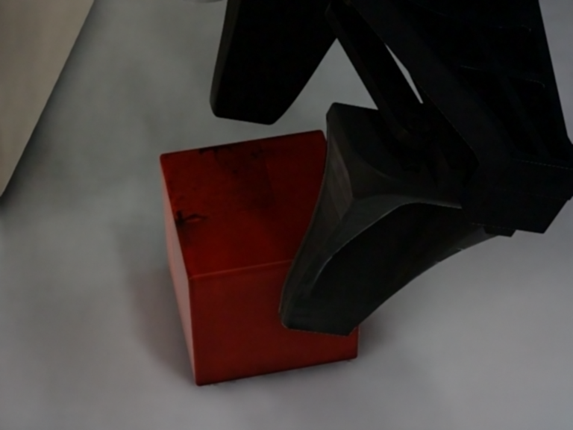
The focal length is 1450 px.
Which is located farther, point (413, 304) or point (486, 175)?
point (413, 304)

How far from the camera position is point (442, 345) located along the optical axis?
1.428 ft

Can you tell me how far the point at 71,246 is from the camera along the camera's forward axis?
0.462 metres

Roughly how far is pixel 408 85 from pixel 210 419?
0.130 metres

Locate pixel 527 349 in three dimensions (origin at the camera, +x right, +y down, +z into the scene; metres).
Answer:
(0.072, 0.040, 0.434)

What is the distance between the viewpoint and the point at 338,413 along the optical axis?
41.8 centimetres

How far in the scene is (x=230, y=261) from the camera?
1.289 ft

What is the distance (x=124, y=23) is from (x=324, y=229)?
21.3 cm

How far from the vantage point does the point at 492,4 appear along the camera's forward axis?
34.1 centimetres

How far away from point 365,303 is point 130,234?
113 millimetres

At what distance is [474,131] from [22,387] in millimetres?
177

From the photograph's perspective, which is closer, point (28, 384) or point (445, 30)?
point (445, 30)

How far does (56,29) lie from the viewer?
0.494 meters

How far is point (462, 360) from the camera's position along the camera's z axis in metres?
0.431

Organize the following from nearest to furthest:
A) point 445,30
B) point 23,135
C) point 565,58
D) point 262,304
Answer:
point 445,30 < point 262,304 < point 23,135 < point 565,58

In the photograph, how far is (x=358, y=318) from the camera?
38.3cm

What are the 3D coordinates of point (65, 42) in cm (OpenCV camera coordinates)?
(-7.7, -6.0, 50.8)

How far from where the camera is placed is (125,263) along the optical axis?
0.457 metres

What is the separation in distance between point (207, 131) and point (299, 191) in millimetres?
95

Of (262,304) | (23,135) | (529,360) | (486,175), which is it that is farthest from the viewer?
(23,135)

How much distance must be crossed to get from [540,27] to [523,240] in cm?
12.7

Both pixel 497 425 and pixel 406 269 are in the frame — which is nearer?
pixel 406 269

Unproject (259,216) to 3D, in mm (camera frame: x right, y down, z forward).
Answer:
(-8, 1, 404)
